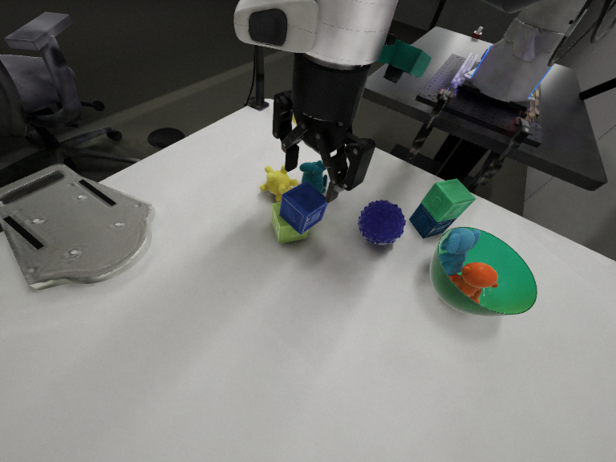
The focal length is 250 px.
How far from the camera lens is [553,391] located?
1.205 feet

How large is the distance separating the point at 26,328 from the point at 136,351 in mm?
147

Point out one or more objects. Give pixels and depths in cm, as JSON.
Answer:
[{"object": "yellow toy", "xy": [284, 184], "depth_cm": 49.2}, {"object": "purple ball", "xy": [377, 224], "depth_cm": 42.8}, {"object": "light blue toy", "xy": [463, 241], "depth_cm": 39.5}, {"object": "green cube", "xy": [445, 195], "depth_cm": 43.7}, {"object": "blue cube", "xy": [307, 206], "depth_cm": 38.0}, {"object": "chair", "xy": [30, 98], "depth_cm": 90.9}]

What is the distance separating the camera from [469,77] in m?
0.67

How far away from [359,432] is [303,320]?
0.15m

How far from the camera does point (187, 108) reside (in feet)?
5.75

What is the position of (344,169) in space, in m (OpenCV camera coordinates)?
(0.047, -0.079, 0.317)

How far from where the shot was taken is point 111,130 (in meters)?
1.39

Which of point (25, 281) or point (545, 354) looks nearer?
point (25, 281)

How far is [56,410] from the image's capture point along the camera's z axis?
0.28m

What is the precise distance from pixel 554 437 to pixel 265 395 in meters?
0.39

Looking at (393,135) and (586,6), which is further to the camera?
(393,135)

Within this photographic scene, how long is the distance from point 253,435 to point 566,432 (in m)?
0.42

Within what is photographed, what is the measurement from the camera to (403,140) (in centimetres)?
189.0

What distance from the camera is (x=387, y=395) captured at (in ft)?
1.10

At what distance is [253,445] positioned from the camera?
28.7 cm

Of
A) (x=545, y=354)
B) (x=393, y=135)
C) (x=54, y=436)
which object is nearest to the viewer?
(x=54, y=436)

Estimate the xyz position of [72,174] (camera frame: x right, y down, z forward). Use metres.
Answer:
(-0.441, -0.106, 0.464)
